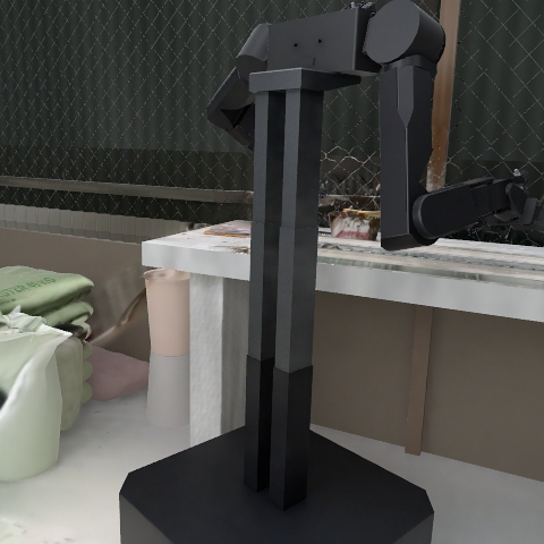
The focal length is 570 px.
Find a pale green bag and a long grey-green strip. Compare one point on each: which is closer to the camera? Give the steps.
Pale green bag: at (7, 392), depth ≈ 176.8 cm
Long grey-green strip: at (466, 274), depth ≈ 130.0 cm
Comparison: 130.0 < 176.8
Closer: long grey-green strip
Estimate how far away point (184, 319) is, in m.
2.165
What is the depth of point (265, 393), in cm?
136.6
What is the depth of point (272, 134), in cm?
123.2
